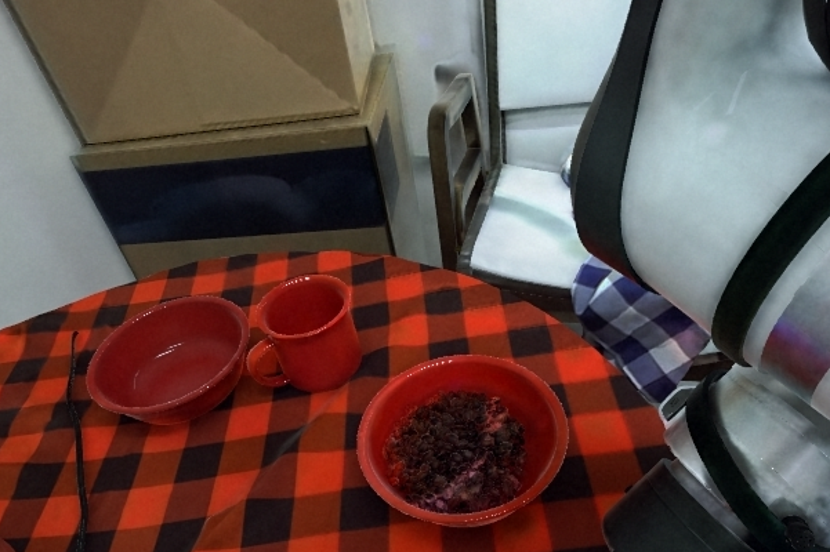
Q1. How wide do my fingers need to spread to hold the red mug?
A. 9 cm
B. 19 cm
A1. A

Q2. the red bowl at (x=542, y=468) how wide
A. 4 cm
B. 8 cm
C. 31 cm
D. 16 cm
A2. D

Q3. Between the red bowl at (x=542, y=468) and the red mug at (x=315, y=320), what's the distance?
A. 29 cm
B. 14 cm
A3. A

